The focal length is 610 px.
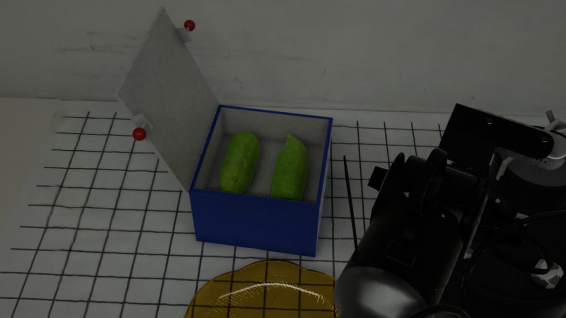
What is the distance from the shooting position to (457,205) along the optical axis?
378mm

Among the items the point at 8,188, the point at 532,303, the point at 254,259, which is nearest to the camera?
the point at 532,303

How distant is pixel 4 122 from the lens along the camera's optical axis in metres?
1.068

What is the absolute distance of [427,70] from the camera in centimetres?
103.8

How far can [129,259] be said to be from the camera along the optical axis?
0.875 meters

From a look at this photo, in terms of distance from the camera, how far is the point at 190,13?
0.983 meters

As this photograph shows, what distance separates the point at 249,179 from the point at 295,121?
12.0 centimetres

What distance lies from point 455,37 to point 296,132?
0.305m

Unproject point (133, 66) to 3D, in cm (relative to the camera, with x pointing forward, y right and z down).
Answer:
(73.9, -18.1, -11.2)

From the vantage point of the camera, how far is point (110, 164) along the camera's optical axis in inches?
39.38

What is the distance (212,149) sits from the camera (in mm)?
905

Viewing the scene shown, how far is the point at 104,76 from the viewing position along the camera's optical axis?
108.9 cm

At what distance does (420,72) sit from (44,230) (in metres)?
0.657

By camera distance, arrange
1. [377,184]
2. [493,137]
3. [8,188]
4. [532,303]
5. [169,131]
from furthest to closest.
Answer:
1. [8,188]
2. [169,131]
3. [532,303]
4. [377,184]
5. [493,137]

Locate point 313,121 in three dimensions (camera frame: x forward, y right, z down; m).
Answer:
(0.921, 0.046, -0.056)

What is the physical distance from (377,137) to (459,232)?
0.683 metres

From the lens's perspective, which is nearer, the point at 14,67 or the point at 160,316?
the point at 160,316

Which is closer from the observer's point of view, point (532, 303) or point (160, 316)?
point (532, 303)

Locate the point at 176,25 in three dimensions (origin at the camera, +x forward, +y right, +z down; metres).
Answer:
(1.001, -0.174, -0.219)

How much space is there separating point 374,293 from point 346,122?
0.757 m

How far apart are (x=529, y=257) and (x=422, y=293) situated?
49.2 centimetres

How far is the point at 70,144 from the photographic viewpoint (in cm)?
103.1

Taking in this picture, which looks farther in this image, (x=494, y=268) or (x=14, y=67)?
(x=14, y=67)
